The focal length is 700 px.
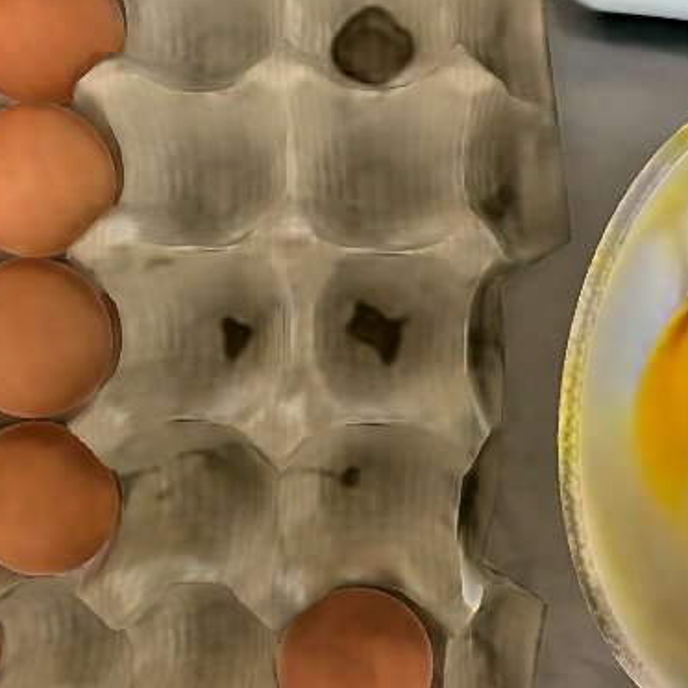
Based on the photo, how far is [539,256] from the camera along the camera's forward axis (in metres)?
0.200

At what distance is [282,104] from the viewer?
0.594ft

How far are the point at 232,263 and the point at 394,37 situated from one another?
0.094 meters

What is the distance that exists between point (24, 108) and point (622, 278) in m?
0.172

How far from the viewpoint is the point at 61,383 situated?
0.584 feet

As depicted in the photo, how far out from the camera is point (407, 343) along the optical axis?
0.218 meters

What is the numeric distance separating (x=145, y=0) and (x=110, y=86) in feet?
0.148

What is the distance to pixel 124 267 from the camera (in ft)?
0.601

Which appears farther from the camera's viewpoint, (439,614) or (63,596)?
(63,596)

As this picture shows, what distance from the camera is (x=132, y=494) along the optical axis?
0.200 metres

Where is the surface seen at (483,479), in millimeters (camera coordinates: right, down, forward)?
(44, 42, 213)

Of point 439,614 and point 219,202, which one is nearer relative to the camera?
point 439,614

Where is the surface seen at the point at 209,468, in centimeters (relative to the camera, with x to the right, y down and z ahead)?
(-4.4, 4.0, 22.1)

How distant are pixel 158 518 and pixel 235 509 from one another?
0.085 ft

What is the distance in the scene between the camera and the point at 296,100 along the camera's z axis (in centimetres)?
18.5

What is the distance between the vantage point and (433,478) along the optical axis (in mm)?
207

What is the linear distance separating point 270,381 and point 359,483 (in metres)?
0.049

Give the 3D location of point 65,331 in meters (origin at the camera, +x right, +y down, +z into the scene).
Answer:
(-0.073, -0.005, 0.174)

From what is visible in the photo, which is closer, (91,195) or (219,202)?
(91,195)

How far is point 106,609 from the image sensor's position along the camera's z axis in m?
0.175

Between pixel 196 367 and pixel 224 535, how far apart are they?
0.054 meters
